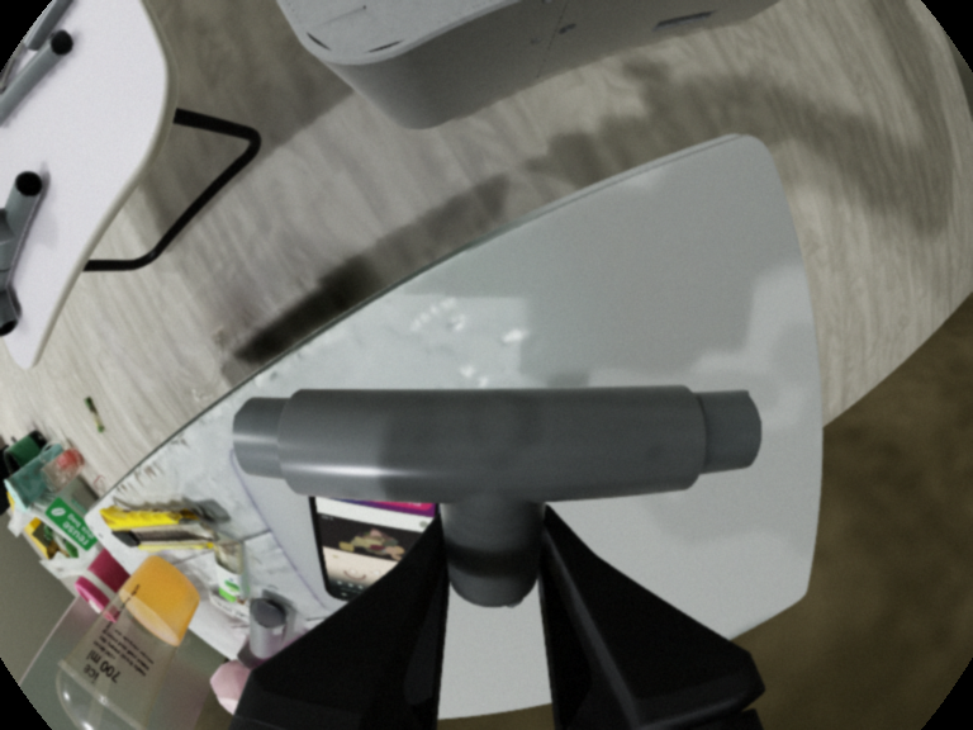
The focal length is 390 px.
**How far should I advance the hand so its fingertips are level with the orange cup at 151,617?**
0.014 metres.

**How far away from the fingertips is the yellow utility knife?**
0.317 metres.

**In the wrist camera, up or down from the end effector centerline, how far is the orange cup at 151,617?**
Down: 0.178 metres.

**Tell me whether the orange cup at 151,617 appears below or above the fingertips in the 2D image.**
Below.

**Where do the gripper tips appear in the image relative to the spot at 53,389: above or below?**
Below.

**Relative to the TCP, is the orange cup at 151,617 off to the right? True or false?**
False.

